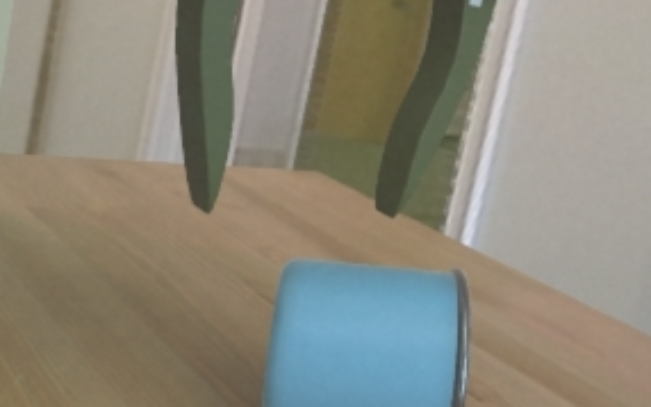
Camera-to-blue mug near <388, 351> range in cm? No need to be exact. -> From the look of it, the blue mug near <388, 351> is 39 cm from the camera.
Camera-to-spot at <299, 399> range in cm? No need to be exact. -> From the look of it, the spot at <299, 399> is 39 cm from the camera.
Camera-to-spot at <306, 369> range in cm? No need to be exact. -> From the look of it, the spot at <306, 369> is 39 cm from the camera.
